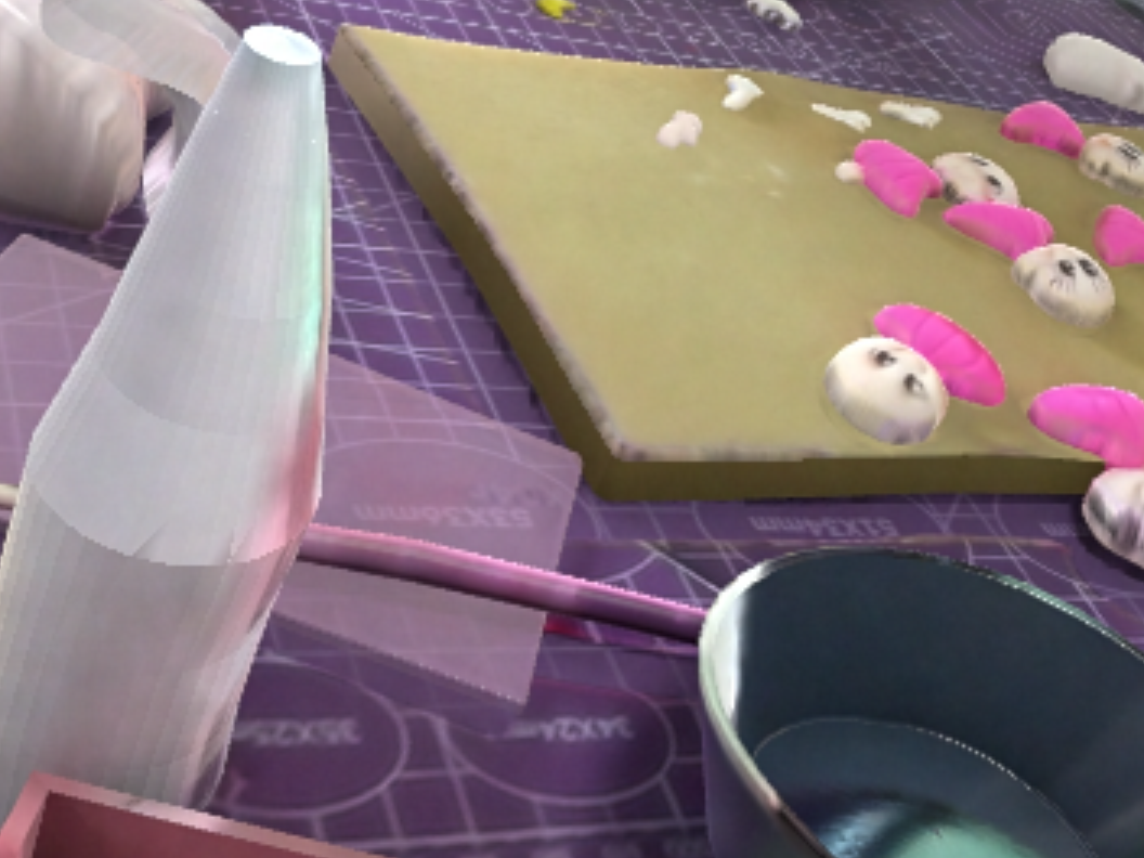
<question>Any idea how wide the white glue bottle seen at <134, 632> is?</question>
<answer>3 cm.</answer>
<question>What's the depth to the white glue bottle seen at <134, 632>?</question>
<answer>18 cm.</answer>
